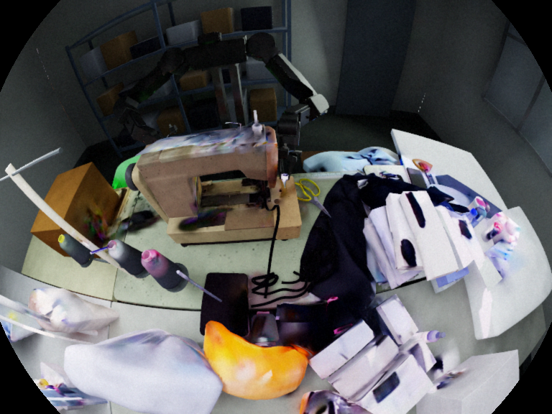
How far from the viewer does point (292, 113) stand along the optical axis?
646 mm

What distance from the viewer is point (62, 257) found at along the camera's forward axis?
0.683 m

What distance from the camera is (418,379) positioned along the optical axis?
0.325 metres

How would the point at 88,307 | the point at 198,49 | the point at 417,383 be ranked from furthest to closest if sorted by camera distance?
1. the point at 198,49
2. the point at 88,307
3. the point at 417,383

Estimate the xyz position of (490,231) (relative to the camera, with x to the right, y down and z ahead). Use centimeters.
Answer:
(105.6, 12.2, 61.2)

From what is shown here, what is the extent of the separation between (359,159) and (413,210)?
0.739 m

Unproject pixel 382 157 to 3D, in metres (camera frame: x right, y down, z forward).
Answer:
(0.684, -0.315, 1.173)

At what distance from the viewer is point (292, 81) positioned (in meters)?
0.761

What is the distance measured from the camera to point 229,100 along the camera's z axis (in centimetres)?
199.2

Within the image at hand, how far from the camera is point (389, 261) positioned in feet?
1.816

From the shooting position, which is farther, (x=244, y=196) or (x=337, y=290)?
(x=244, y=196)

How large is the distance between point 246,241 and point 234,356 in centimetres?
44.1

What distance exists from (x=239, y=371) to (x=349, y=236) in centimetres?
57.0

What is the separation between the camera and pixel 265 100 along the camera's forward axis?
203.2cm

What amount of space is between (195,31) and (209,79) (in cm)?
62.5

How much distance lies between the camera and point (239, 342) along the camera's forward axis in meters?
0.347

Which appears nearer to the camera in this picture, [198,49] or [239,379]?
[239,379]
